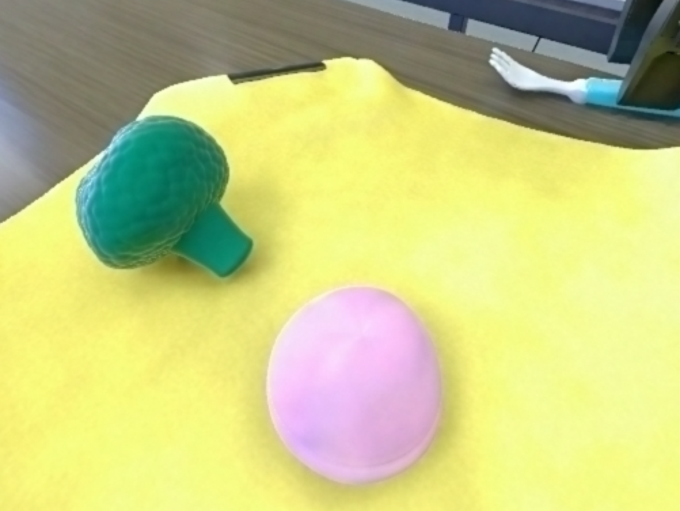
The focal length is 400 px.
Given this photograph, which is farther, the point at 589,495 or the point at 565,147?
the point at 565,147

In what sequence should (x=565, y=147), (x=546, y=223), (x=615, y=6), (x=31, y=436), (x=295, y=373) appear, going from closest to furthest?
(x=295, y=373) < (x=31, y=436) < (x=546, y=223) < (x=565, y=147) < (x=615, y=6)

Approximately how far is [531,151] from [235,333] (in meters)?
0.146

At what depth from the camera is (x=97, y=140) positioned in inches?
7.54

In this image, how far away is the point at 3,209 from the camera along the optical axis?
0.165m

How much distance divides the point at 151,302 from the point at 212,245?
0.031 meters

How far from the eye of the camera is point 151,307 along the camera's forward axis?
0.133 meters

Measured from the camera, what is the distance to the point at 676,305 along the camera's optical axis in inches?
5.04

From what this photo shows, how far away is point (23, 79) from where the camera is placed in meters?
0.226

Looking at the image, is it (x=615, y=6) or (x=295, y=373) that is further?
(x=615, y=6)

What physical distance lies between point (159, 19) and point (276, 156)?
0.563ft

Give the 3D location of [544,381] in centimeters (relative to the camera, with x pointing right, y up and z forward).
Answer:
(5.9, -3.6, 11.4)

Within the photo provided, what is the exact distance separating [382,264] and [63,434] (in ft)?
0.339

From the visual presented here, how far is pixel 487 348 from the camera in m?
0.121

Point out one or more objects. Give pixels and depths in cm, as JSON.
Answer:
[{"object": "toy fork", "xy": [505, 65], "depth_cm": 20.6}, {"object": "pink ball", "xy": [352, 345], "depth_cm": 7.9}]

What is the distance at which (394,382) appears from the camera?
0.079 meters

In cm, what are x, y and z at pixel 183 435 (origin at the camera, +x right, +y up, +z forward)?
(-4.1, -4.7, 10.9)

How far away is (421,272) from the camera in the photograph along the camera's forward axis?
5.46 inches
